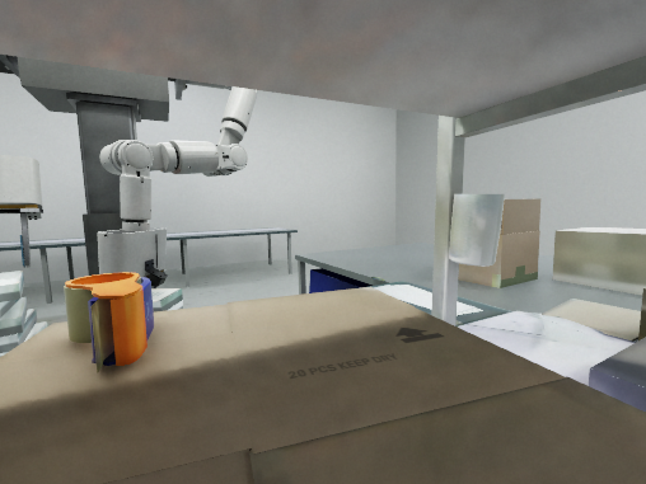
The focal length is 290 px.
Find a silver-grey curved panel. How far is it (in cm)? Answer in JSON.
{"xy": [482, 220], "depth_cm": 49.2}
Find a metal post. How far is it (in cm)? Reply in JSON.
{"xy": [449, 170], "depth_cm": 53.8}
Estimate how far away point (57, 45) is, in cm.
26.4
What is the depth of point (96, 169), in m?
0.739
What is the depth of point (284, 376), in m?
0.232
